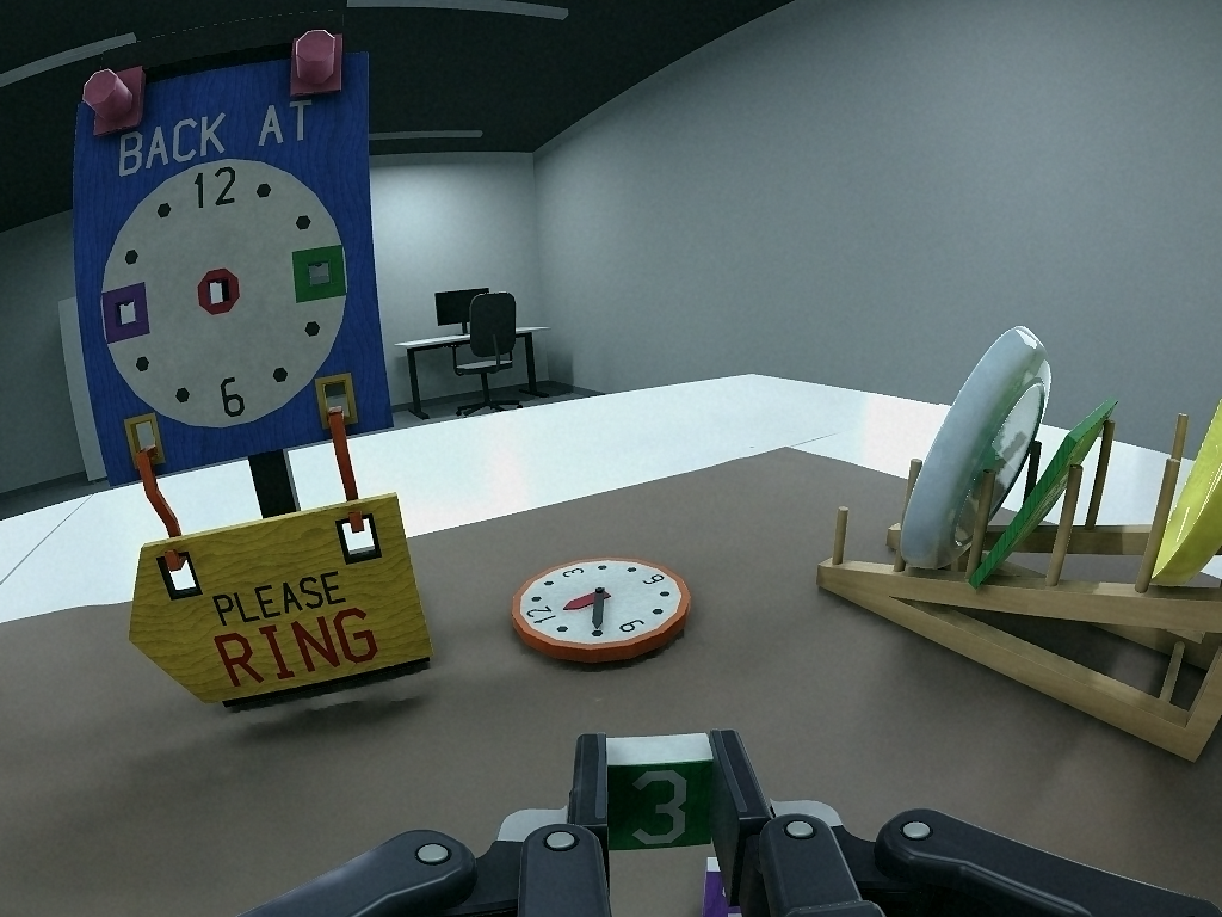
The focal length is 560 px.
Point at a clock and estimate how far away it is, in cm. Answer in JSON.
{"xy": [562, 627], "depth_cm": 35.9}
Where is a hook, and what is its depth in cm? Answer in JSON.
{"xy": [148, 482], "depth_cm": 21.0}
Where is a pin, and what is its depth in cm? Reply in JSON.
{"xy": [316, 50], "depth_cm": 17.8}
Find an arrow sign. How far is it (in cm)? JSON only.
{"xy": [306, 619], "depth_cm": 27.0}
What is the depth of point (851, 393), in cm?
119.6
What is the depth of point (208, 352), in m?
0.219
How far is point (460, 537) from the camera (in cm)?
54.2
